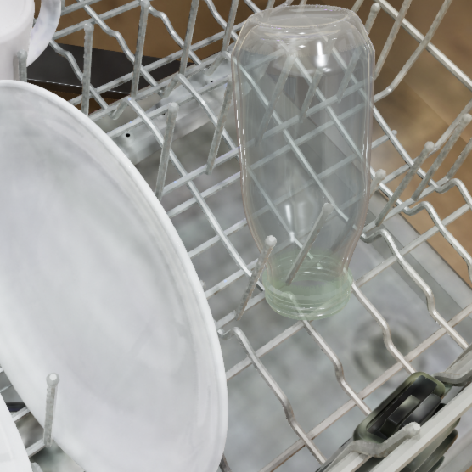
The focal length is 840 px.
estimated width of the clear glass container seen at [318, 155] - 7 cm
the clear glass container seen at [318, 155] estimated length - 17 cm
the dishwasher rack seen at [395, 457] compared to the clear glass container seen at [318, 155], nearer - the dishwasher rack
